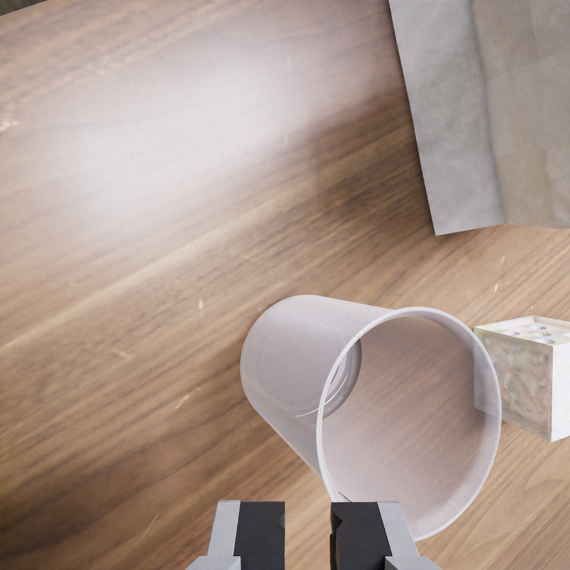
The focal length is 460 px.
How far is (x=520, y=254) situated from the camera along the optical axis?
0.294 m

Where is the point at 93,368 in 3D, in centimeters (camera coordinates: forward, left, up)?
(19.9, 8.3, -3.6)

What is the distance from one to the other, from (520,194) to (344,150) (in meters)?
0.089

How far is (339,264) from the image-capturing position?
0.242m

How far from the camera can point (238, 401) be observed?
0.227 m

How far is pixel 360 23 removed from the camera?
232mm

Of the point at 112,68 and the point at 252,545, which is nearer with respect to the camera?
the point at 252,545

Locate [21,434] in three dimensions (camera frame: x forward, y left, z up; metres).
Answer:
(0.190, 0.109, -0.062)

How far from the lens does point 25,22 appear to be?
176 mm

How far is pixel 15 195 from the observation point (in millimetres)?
181

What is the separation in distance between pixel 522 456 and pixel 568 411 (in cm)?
8.6

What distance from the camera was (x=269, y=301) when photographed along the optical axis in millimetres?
228

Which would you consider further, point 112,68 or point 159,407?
point 159,407

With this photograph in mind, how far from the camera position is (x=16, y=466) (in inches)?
7.51

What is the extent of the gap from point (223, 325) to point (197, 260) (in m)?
0.033

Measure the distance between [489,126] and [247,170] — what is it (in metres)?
0.126

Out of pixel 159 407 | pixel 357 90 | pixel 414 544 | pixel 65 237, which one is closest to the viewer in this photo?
pixel 414 544
